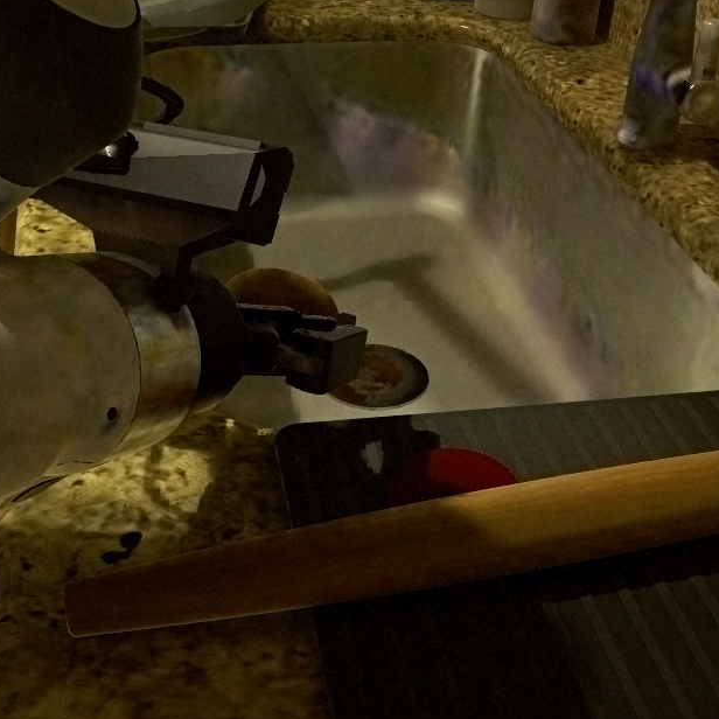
[INFO] camera depth of the wooden rolling pin near (446, 558): 49 cm.
[INFO] nearer the camera, the point at (207, 142) or the point at (337, 438): The point at (207, 142).
[INFO] depth at the point at (26, 106): 33 cm.
[INFO] distance camera to the point at (292, 298): 61 cm.
[INFO] the point at (124, 6) vs the point at (53, 251) closest: The point at (124, 6).
[INFO] distance camera to the point at (309, 291): 61 cm.
